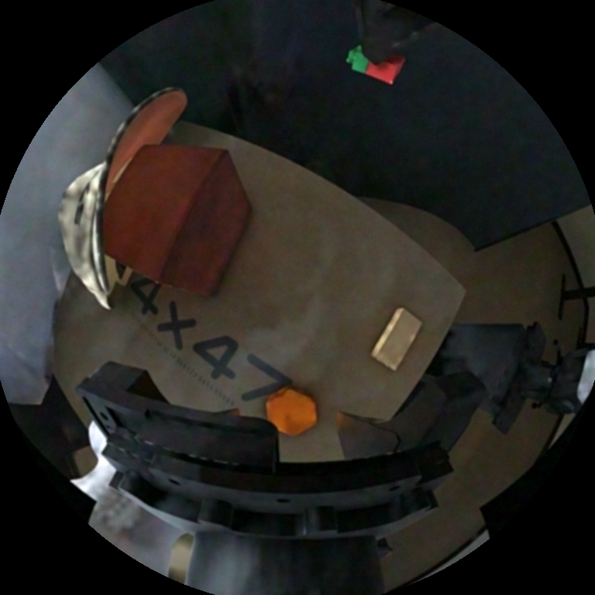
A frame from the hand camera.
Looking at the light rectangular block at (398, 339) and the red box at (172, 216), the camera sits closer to the red box.
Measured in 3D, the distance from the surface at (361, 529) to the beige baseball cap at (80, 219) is 9.6 inches.
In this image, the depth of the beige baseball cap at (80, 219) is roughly 4.1 inches.
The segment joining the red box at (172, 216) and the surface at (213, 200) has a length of 1.4 inches.
